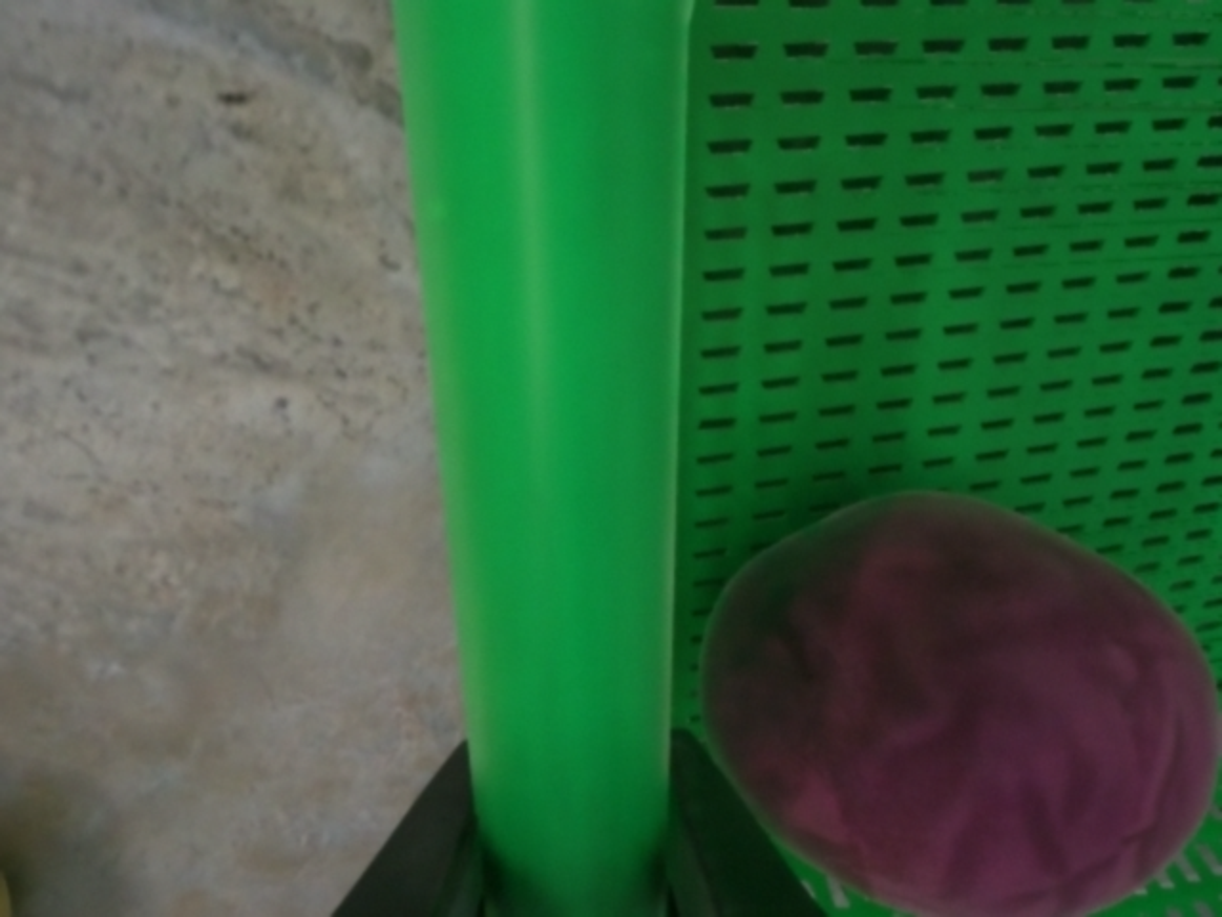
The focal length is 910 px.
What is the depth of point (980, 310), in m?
0.17
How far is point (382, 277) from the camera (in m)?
0.15
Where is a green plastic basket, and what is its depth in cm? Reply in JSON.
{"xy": [587, 556], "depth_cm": 5.5}
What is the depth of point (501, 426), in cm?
5.2
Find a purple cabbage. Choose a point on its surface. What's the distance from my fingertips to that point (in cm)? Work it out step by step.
Where the fingertips would meet: at (570, 778), depth ~ 9.5 cm
Purple cabbage: at (892, 640), depth ~ 12.7 cm
Forward = object depth - fingertip depth = 12.7 - 9.5 = 3.2 cm
Right of the fingertips ~ 4.3 cm
Down from the fingertips ~ -0.8 cm
Straight-line distance = sqrt(forward**2 + right**2 + down**2) = sqrt(3.2**2 + 4.3**2 + (-0.8)**2) = 5.4 cm
